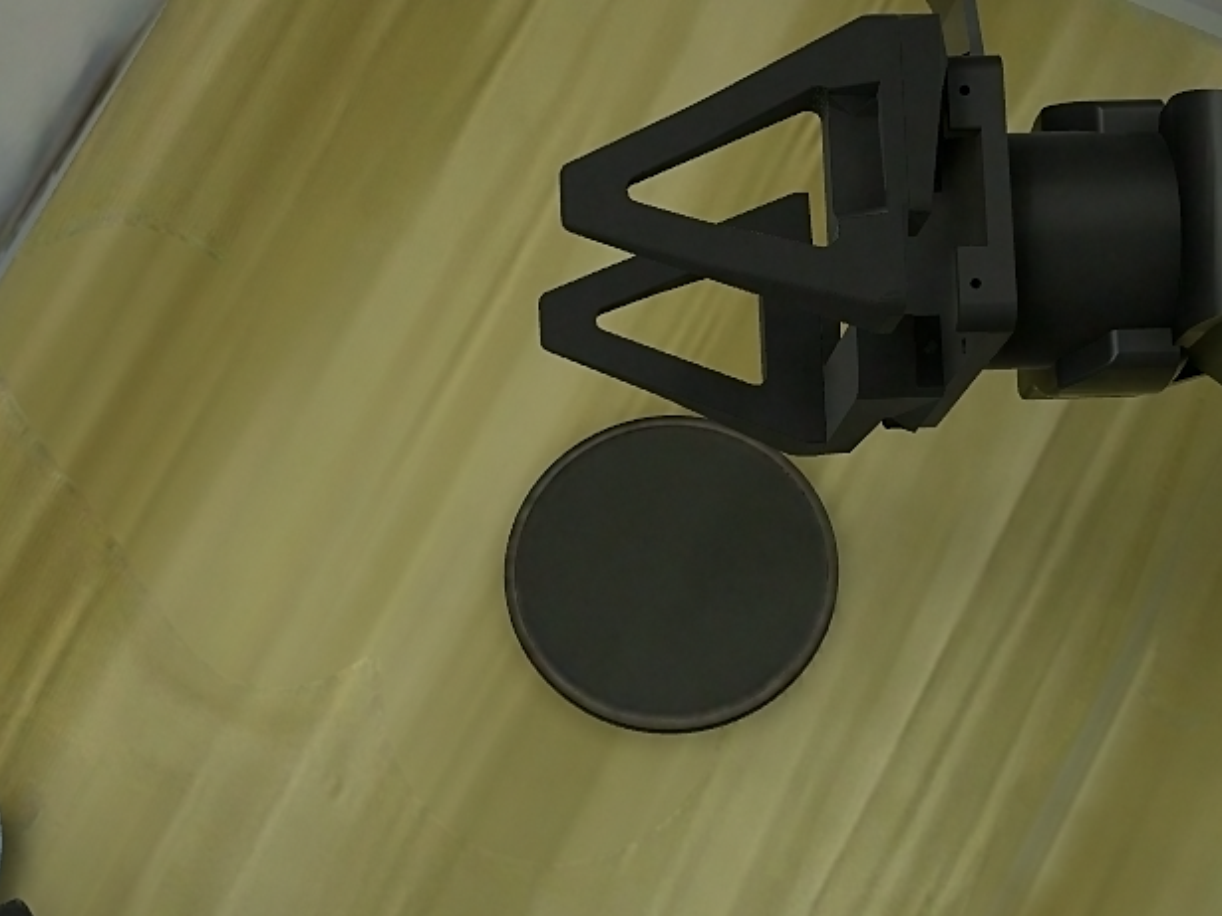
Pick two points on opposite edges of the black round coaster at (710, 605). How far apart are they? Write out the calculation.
Actual size ≈ 11.0 cm
Edge pixels: (522, 502), (818, 650)
Size in pixels = sqrt((818 - 522)^2 + (650 - 502)^2) = 331 px
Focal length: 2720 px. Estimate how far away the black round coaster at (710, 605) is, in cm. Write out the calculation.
Depth = focal length * actual size / size in pixels = 2720 * 11.0 / 331 = 90.4 cm
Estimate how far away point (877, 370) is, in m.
0.663
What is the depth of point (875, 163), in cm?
59.9
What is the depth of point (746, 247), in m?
0.600
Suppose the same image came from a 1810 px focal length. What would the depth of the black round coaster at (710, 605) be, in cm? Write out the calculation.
Depth = focal length * actual size / size in pixels = 1810 * 11.0 / 331 = 60.2 cm
